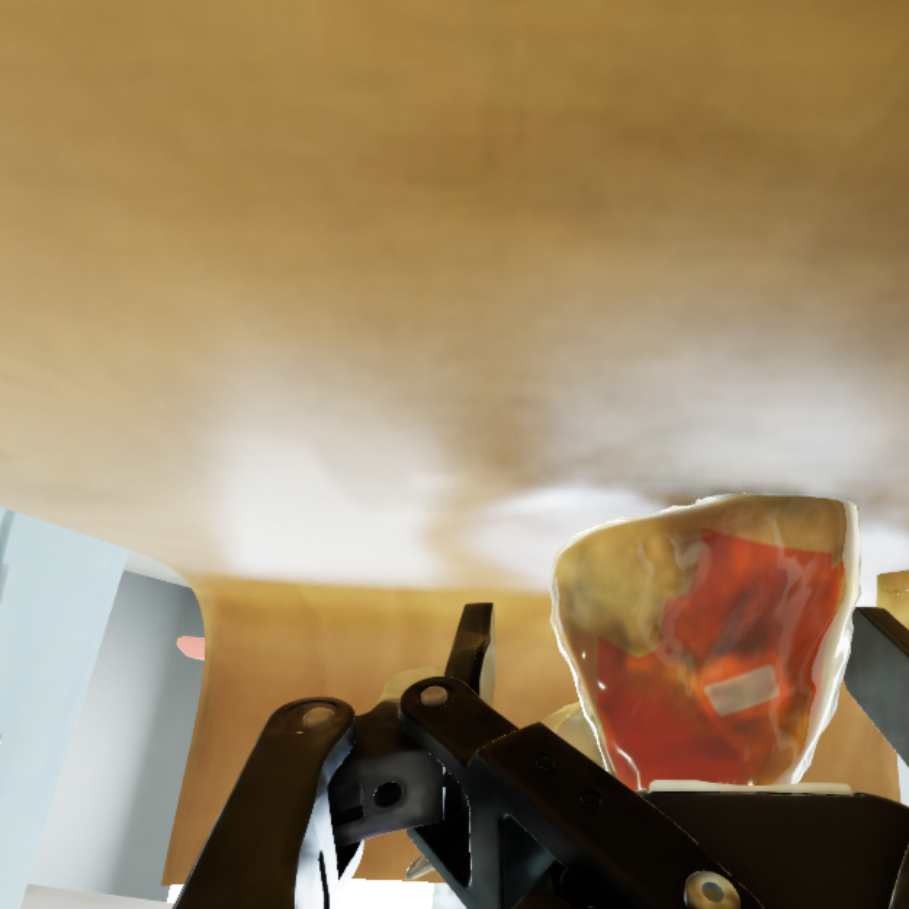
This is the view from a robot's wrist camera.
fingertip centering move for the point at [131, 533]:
left by 6.3 inches, then up by 0.5 inches
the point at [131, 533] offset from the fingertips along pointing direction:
1.4 inches
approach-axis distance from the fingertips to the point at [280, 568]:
3.4 inches
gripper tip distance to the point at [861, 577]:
3.2 inches
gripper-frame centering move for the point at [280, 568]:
left by 5.3 inches, then down by 0.8 inches
